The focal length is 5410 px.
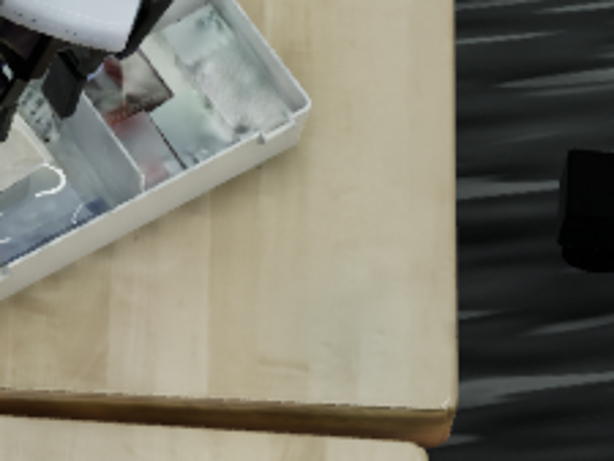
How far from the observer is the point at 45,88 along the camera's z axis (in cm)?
279.2

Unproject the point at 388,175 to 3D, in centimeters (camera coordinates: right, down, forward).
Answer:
(4.4, -2.9, 287.7)

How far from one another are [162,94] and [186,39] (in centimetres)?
3.5

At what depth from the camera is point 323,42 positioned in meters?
2.913

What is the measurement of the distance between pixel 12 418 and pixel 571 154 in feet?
3.757

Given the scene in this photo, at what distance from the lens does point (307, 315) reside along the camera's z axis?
2.830 m

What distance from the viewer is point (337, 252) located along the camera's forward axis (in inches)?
112.22

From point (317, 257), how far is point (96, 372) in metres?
0.137

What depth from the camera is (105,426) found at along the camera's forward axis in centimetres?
278.5

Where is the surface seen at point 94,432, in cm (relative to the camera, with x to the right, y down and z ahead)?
(-10.9, 10.4, 278.3)

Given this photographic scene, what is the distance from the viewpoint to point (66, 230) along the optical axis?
283.0 centimetres

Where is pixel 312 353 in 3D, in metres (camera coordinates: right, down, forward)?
(0.003, 0.064, 2.819)

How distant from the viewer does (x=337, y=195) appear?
2867mm

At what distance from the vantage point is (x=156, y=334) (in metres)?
2.815

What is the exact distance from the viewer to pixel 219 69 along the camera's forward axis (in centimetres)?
287.2
